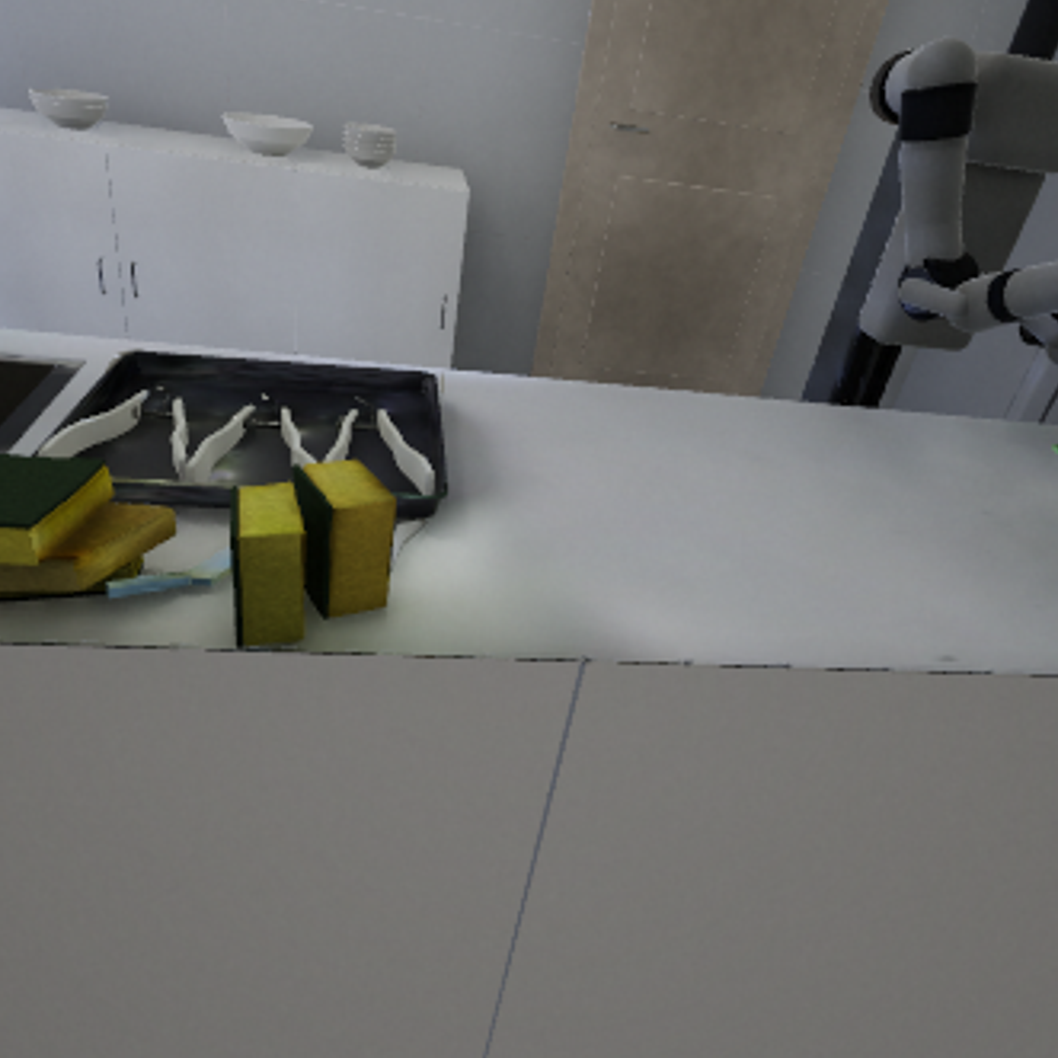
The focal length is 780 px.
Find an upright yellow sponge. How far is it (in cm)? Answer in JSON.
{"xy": [343, 573], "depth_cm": 56.7}
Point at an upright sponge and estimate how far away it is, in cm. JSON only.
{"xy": [254, 557], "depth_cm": 51.0}
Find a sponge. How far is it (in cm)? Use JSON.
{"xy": [78, 557], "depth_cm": 53.2}
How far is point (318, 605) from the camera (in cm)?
58.7
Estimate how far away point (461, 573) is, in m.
0.659
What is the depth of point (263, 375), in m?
0.923
